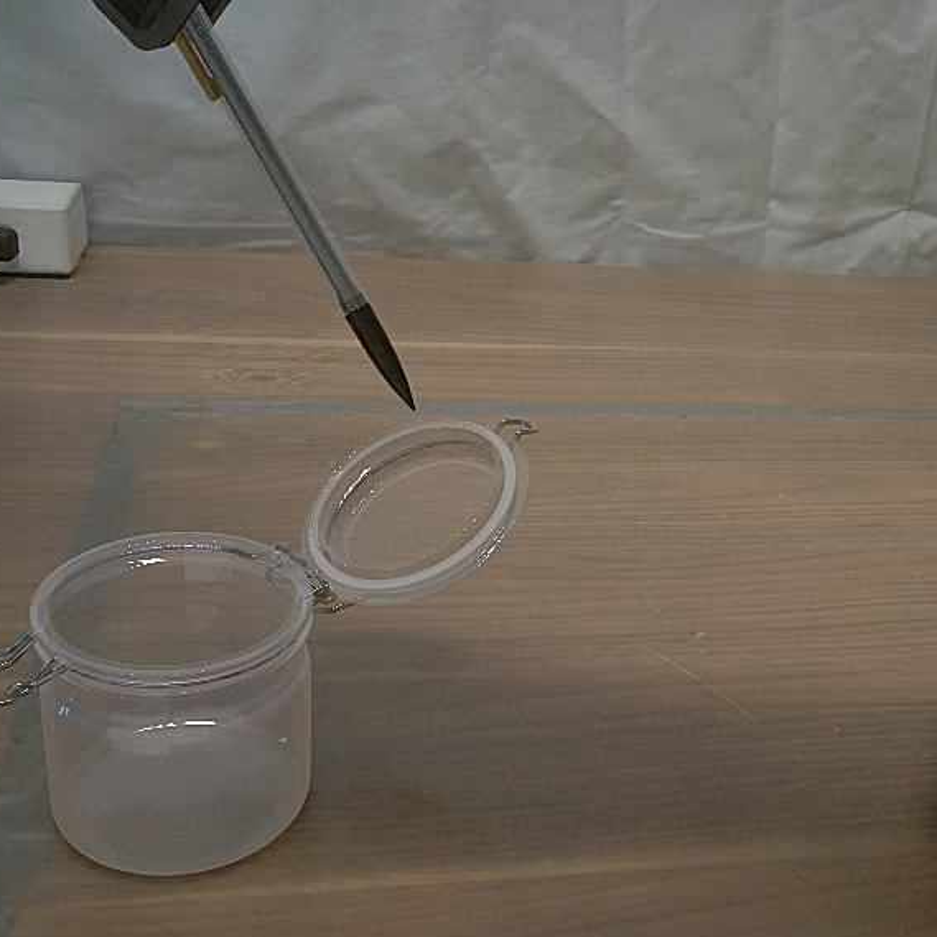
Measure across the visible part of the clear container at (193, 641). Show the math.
Physical size ≈ 17.7 cm
Opposite edges: (52, 816), (452, 416)
Size in the image = √((452 - 52)² + (816 - 416)²) = 566 px
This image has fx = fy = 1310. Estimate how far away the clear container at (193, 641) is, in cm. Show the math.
Distance from the camera = focal length × physical size / size in the image = 1310 × 17.7 / 566 = 41.0 cm
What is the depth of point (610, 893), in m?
0.405
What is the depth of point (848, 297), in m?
0.980
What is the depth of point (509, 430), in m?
0.702
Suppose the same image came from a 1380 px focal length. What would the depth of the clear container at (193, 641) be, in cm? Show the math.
Distance from the camera = focal length × physical size / size in the image = 1380 × 17.7 / 566 = 43.2 cm
